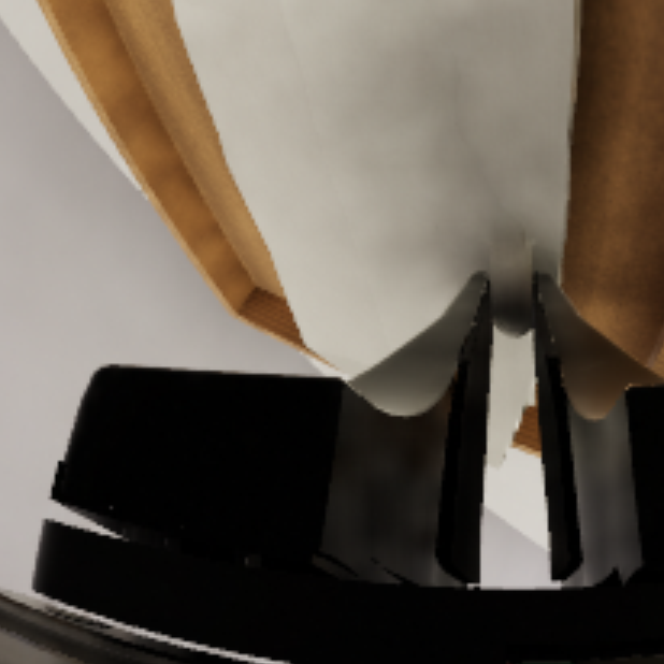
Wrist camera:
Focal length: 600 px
Q1. Is the surface at <626, 236> less than 50 millimeters out from the lens?
A1. nope

Q2. What's the depth of the surface at <456, 46> in this frame? Report lengths in millimeters.
A2. 94 millimeters

Q3. How far off is the surface at <275, 588> from whoever took this picture? Report lengths in millimeters.
A3. 31 millimeters

Q4. How far back from the lens is the surface at <272, 37>? Report lengths in millimeters.
A4. 111 millimeters

Q5. Please tell me the depth of the surface at <472, 294> as seen from the camera. Report lengths in millimeters.
A5. 121 millimeters

Q6. How long would a straight line from the surface at <272, 37> to the surface at <275, 588> be? Report lengths in millimeters.
A6. 107 millimeters

Q7. What's the depth of the surface at <127, 88> in this frame? Report lengths in millimeters.
A7. 182 millimeters

